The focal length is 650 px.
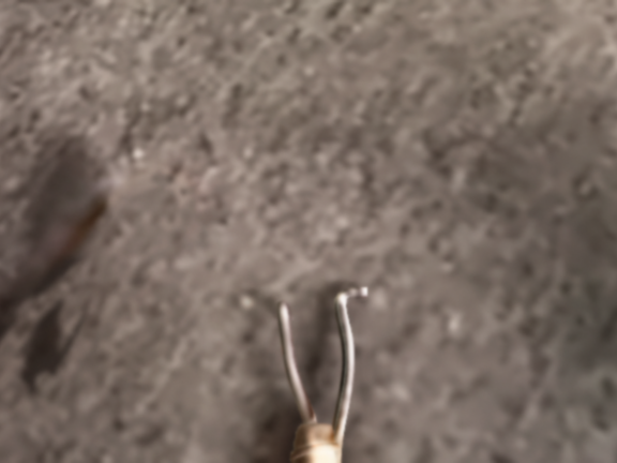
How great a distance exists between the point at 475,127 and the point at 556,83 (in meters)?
0.03

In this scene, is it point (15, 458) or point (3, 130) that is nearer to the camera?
point (15, 458)

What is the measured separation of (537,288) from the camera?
0.17 meters

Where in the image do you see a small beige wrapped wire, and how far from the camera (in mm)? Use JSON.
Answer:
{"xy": [315, 435], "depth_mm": 152}

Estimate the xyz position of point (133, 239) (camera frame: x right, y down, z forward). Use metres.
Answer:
(-0.048, 0.002, 0.181)

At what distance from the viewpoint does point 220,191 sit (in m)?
0.18

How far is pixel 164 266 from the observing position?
0.584ft

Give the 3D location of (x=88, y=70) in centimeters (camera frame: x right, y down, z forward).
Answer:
(-6.6, -4.9, 19.7)

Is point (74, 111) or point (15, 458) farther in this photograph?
point (74, 111)

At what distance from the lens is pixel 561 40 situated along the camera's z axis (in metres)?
0.19

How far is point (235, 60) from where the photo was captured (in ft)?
0.64

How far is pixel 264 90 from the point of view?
19.2cm

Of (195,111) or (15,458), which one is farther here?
(195,111)

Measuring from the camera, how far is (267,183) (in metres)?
0.18

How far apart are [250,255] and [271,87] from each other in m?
0.05

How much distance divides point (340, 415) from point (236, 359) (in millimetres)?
32

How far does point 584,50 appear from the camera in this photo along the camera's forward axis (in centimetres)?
19.1

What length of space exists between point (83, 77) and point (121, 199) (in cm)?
4.2
